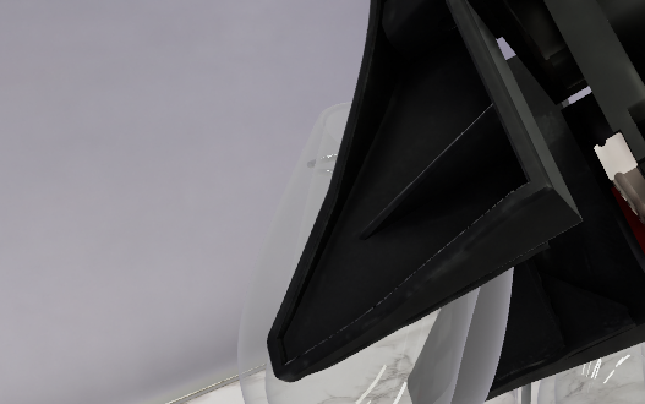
- depth reading for pixel (357, 268): 214 mm
- depth to pixel (634, 219): 222 mm
- depth order pixel (86, 353) vs pixel (359, 344) - farther: Pixel (86, 353)
- d_depth(pixel (80, 263), pixel (356, 325)): 550 mm
- pixel (26, 22) camera range: 701 mm
- pixel (634, 219) to pixel (80, 263) dist: 595 mm
